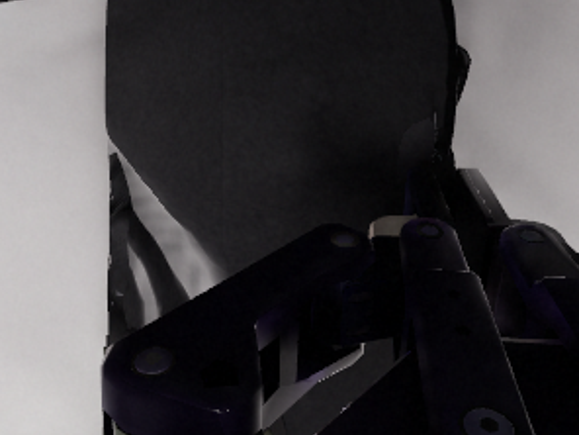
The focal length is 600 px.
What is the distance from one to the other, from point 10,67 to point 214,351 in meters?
0.204

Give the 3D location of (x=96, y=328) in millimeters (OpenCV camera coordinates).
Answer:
(-79, 44, 260)

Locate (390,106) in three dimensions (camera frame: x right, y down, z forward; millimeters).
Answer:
(30, -33, 173)

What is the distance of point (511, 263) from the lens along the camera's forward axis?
0.393ft

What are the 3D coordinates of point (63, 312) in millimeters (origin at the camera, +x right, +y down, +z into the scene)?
(-93, 37, 259)

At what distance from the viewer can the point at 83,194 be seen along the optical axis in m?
0.253

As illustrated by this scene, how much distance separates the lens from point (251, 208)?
0.193 meters

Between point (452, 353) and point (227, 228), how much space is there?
0.395ft

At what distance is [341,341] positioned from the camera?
12.5 centimetres

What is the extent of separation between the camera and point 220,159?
0.639 feet

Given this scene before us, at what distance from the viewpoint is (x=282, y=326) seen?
0.107 metres

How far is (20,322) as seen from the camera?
0.261 m

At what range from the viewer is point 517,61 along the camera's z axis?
0.237m

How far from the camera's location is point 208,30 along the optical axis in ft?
0.631
